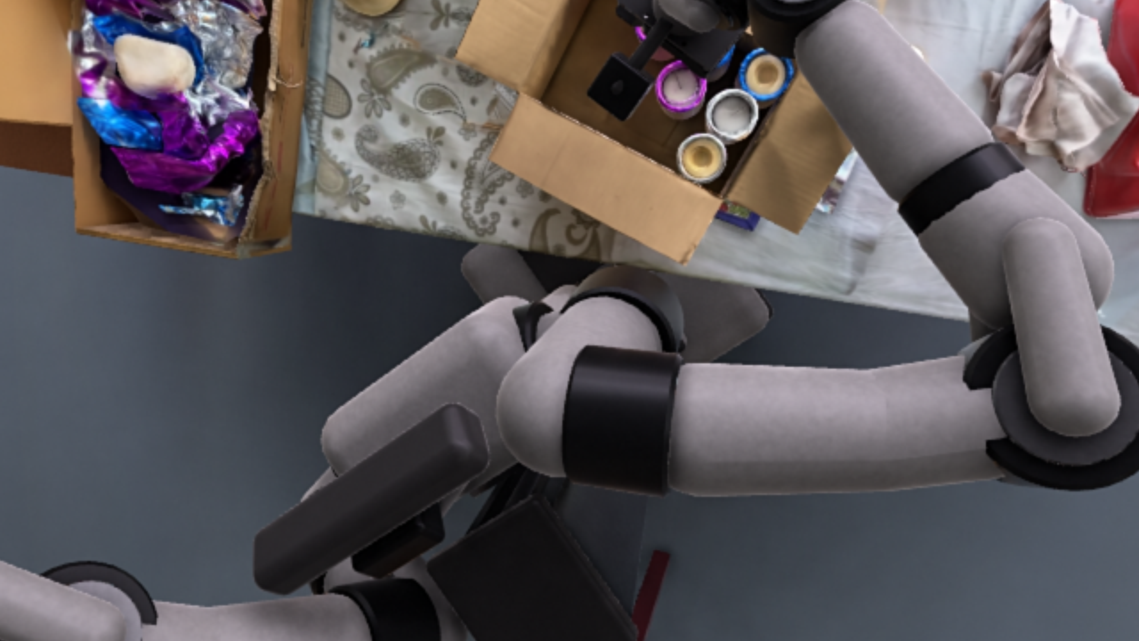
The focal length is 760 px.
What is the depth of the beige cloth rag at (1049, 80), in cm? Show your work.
Real size ~ 14.2 cm
Edges: (1011, 46), (1116, 140)
Size in pixels = sqrt((1116 - 1011)**2 + (140 - 46)**2) = 141 px
Depth = focal length * real size / size in pixels = 760 * 14.2 / 141 = 76.5 cm
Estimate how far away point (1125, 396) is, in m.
0.368
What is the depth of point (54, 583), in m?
0.413
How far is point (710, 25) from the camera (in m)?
0.533
